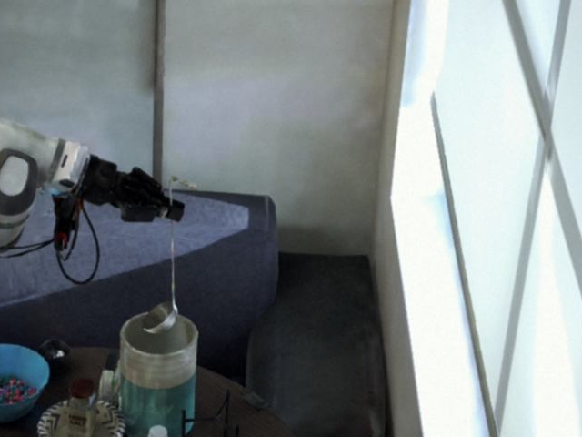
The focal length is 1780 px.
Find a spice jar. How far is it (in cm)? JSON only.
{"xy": [84, 419], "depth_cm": 305.4}
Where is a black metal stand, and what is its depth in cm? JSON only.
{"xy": [218, 413], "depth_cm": 302.6}
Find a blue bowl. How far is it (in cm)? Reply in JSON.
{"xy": [28, 360], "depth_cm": 319.2}
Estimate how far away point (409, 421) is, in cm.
368.0
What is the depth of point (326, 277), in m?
4.39
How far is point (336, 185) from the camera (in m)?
4.58
